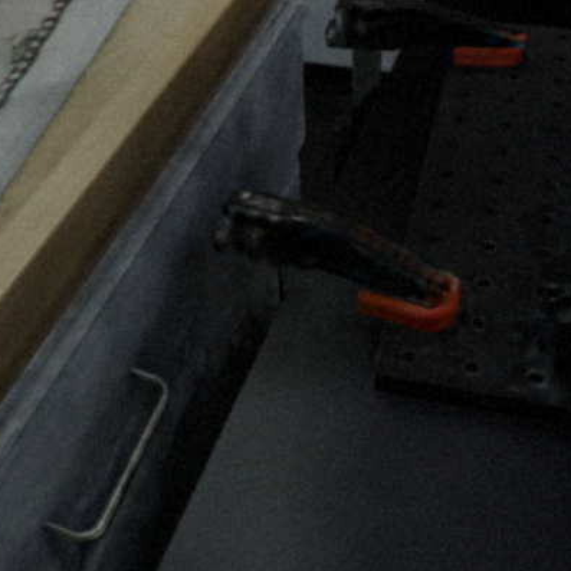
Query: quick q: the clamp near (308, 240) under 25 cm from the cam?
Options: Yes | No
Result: No
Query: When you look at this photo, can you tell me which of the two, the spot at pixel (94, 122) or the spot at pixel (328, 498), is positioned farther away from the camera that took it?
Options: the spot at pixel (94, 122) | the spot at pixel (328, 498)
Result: the spot at pixel (94, 122)
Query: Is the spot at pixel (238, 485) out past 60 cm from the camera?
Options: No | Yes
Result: No
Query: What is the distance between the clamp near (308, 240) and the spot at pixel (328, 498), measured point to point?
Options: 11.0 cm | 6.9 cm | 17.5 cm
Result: 11.0 cm
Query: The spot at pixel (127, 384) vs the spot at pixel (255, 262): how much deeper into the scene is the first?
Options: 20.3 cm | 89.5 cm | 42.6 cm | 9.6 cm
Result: 9.6 cm
